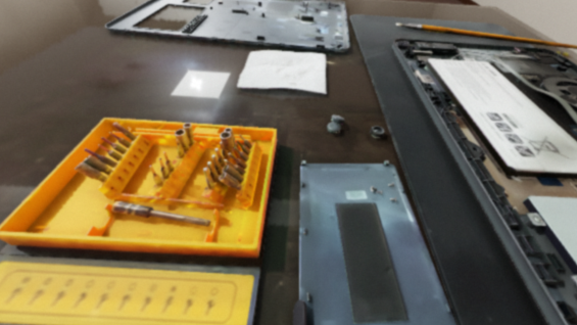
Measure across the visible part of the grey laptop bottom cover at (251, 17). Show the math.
Real size ≈ 38.7 cm
Endpoints: (136, 7), (348, 26)
Apparent size = √((348 − 136)² + (26 − 7)²) = 213 px
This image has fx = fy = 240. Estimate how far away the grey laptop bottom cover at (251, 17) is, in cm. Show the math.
Distance = focal length × real size / apparent size = 240 × 38.7 / 213 = 43.6 cm
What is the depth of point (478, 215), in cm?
17.6
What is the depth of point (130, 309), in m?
0.13
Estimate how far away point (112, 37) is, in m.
0.36
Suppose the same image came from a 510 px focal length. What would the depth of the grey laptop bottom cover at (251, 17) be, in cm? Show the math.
Distance = focal length × real size / apparent size = 510 × 38.7 / 213 = 92.7 cm
